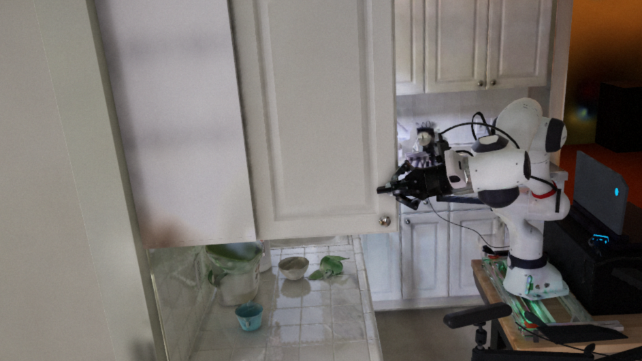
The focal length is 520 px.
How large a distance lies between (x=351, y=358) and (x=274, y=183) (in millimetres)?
659

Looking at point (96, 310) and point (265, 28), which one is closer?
point (265, 28)

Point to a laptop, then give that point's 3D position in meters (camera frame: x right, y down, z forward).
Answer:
(618, 225), at (1.025, 0.156, 1.810)

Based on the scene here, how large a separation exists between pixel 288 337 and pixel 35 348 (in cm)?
75.8

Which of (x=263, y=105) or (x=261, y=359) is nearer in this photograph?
(x=263, y=105)

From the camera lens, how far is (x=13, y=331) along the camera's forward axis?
138.3cm

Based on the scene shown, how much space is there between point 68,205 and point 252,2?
66.9 cm

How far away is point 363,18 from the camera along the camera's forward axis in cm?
120.3

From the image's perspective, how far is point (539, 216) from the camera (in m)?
1.789

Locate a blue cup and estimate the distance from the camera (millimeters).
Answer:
[254, 311], 1855 millimeters

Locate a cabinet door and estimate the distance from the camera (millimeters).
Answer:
[420,219], 3242 millimeters

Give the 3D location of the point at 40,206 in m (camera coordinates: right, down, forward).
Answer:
(-0.695, 0.063, 1.271)

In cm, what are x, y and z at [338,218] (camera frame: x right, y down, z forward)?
(4.6, 10.0, 135.6)

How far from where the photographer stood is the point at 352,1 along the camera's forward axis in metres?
1.186

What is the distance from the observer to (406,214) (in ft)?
10.623

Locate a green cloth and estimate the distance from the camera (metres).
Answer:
[327, 271], 2.133 metres

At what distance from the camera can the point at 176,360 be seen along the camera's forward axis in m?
1.553

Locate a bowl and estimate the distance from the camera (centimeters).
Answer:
(291, 266), 218.3 centimeters

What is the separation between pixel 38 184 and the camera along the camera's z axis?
1253 millimetres

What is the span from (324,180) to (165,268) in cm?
56.2

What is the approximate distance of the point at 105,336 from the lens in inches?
54.70

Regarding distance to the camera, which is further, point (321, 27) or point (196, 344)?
point (196, 344)
